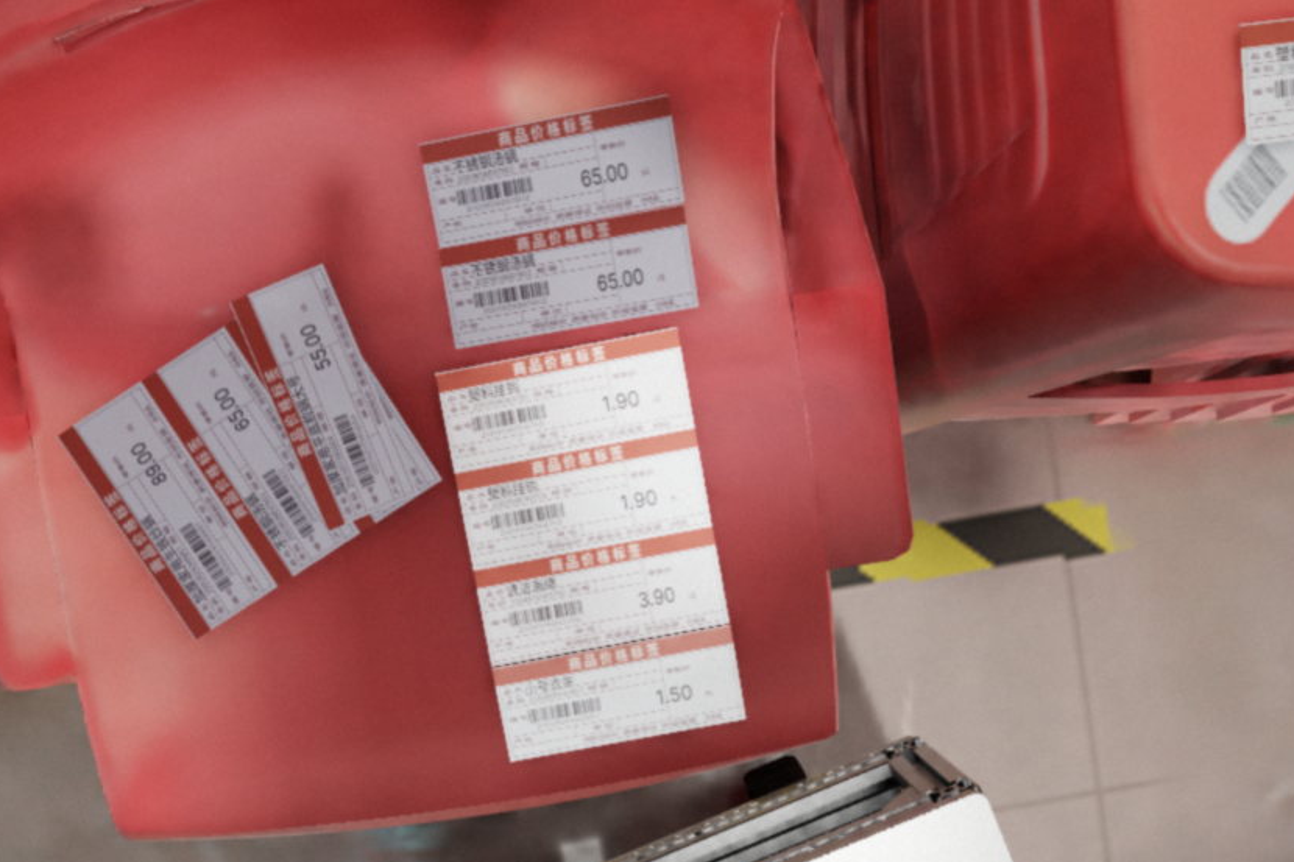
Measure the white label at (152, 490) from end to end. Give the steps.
Real size ≈ 9.3 cm
Edges: (98, 409), (235, 613)
Size in pixels = √((235 − 98)² + (613 − 409)²) = 246 px
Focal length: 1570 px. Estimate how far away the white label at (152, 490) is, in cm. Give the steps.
Depth = focal length × real size / size in pixels = 1570 × 9.3 / 246 = 59.4 cm
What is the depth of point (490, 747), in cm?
61.4
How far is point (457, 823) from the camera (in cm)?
136.1
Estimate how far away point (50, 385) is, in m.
0.598
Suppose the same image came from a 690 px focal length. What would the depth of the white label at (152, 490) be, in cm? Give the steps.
Depth = focal length × real size / size in pixels = 690 × 9.3 / 246 = 26.1 cm
